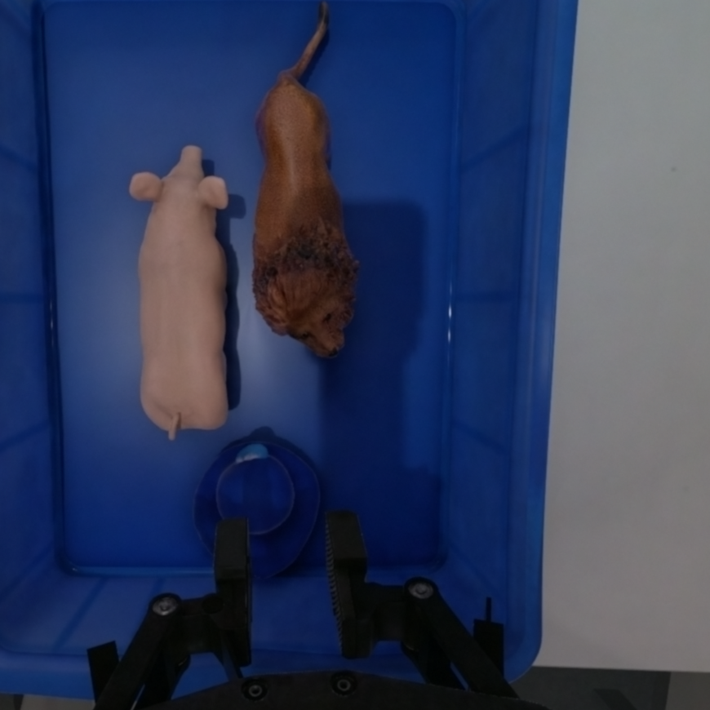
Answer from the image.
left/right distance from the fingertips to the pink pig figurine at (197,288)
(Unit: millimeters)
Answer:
26 millimetres left, approximately.
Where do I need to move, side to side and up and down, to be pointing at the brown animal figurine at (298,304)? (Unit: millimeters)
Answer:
4 millimetres right and 52 millimetres up should do it.
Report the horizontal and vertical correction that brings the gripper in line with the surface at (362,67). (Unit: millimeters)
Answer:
Move 34 millimetres right and 110 millimetres up to align with the surface at (362,67).
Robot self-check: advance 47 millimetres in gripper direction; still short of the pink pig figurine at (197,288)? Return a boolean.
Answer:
true
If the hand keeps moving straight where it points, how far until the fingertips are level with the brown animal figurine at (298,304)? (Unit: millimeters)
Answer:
Around 41 millimetres to go.
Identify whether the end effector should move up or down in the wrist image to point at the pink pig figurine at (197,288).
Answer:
Move the hand up.
